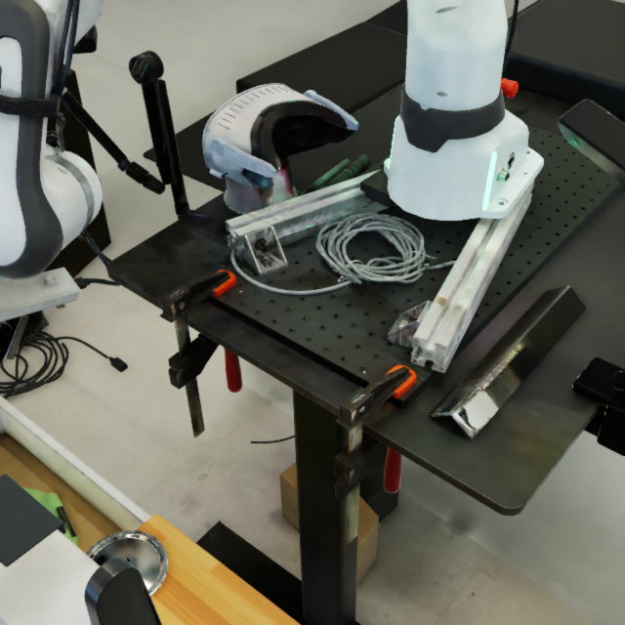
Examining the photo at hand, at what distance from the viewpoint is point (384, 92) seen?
8.598 feet

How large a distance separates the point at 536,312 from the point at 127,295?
1.433 meters

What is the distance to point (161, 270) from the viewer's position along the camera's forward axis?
1066mm

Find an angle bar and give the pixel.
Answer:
(507, 354)

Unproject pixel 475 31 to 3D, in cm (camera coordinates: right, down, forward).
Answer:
(17.5, -30.1, 89.8)

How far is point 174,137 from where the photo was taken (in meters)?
1.092

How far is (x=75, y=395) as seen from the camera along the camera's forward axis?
6.310ft

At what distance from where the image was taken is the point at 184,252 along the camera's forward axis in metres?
1.094

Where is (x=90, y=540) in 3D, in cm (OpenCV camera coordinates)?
(-28.1, 28.8, 105.7)

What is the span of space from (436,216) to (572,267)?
190 millimetres

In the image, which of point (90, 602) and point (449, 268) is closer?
point (90, 602)

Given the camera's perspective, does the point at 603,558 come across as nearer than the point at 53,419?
Yes

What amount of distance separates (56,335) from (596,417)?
4.957ft

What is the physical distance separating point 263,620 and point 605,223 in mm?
677

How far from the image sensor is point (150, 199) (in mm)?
2538

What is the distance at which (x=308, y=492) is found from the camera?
119.6cm

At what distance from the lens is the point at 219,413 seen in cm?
187.5

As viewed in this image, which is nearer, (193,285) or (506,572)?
(193,285)
